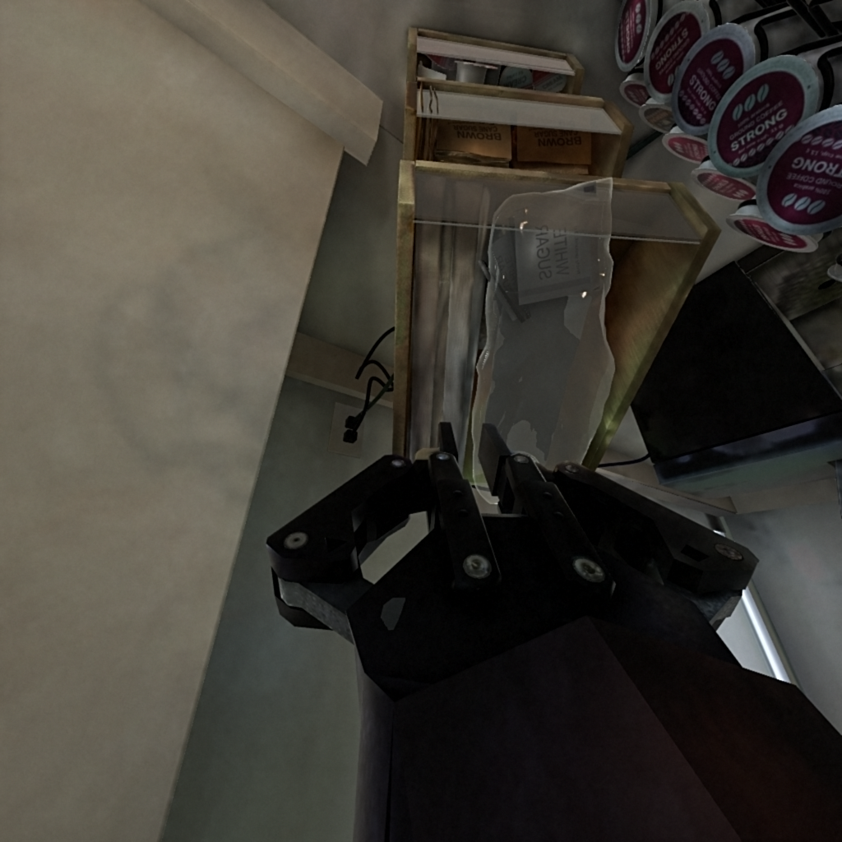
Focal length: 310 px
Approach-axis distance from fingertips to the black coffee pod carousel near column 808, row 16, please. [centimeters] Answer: 8.2 cm
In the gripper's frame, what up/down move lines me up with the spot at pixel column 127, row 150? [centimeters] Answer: up 14.9 cm
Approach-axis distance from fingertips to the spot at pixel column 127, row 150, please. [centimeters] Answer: 6.8 cm
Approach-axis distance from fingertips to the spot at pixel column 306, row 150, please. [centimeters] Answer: 18.5 cm
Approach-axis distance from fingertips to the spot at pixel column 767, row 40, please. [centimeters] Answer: 8.6 cm
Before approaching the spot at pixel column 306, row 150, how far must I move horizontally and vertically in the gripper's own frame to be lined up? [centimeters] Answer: left 12.1 cm / up 18.9 cm
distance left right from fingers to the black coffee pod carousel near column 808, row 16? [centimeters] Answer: right 18.6 cm
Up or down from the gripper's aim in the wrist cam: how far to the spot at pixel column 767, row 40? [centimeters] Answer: up 20.5 cm
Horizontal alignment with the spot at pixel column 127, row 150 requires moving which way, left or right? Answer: left
